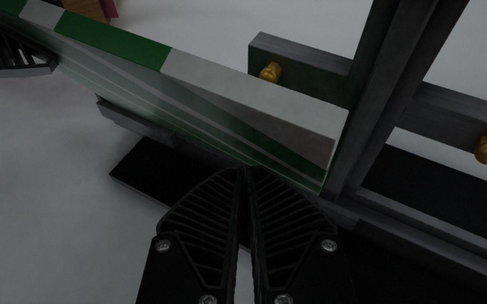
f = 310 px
Distance between end-effector fingertips and the pink slab located at 110,9? Use a full sentence.
The Euclidean distance from the gripper fingertips to the pink slab located at 110,9 is 27 cm.
How far must I translate sideways so my jaws align with the spot at pixel 97,232? Use a full sentence.
To be in line with the spot at pixel 97,232, the fingertips should slide 9 cm to the left.
Does the end effector need a leftward or rightward shift to align with the spot at pixel 46,147? Use a full sentence.
Relative to the gripper, the spot at pixel 46,147 is on the left.
my fingertips and the spot at pixel 201,14, less than 20 cm apart? True or false?
false
Teleop check — nudging the hand 4.4 cm forward, would it still be short of the spot at pixel 46,147? True or false?
true
